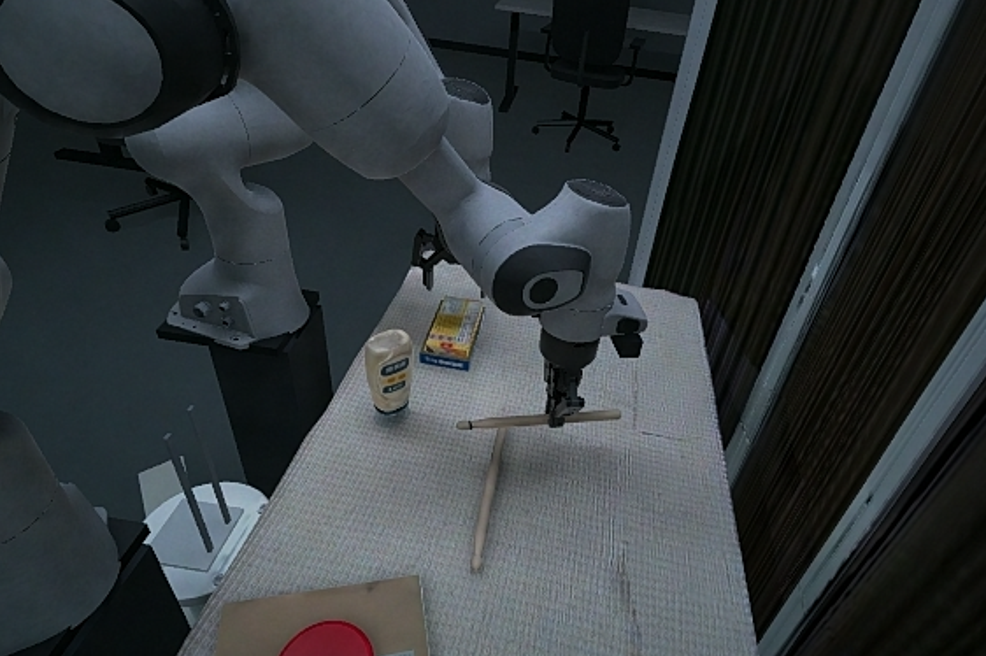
depth reading for the plain wooden drumstick near (486, 493): 783 millimetres
depth reading for the mayonnaise bottle near (392, 393): 841 millimetres
depth reading for the wooden drumstick near (483, 423): 800 millimetres
depth reading for the yellow food packet near (455, 311): 1055 millimetres
the mayonnaise bottle near (392, 393) grip opening: 64 millimetres
